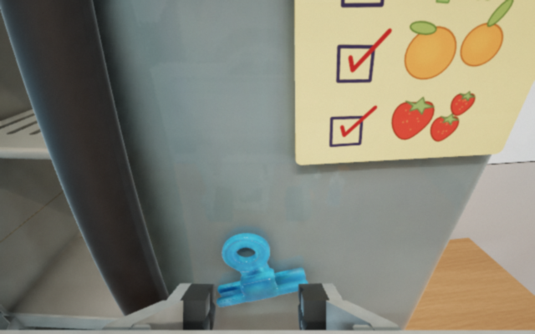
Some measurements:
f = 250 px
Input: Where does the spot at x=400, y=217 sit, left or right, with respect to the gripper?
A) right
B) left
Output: A) right
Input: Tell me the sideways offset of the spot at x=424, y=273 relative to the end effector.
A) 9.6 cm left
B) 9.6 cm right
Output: B) 9.6 cm right
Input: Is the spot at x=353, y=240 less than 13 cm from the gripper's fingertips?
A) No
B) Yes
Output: B) Yes
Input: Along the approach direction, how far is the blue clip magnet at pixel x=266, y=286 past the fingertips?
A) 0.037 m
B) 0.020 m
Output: B) 0.020 m
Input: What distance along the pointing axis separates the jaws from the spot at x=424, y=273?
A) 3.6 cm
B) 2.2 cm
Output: A) 3.6 cm
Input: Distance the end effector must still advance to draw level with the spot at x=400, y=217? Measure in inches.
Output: 0.5 in
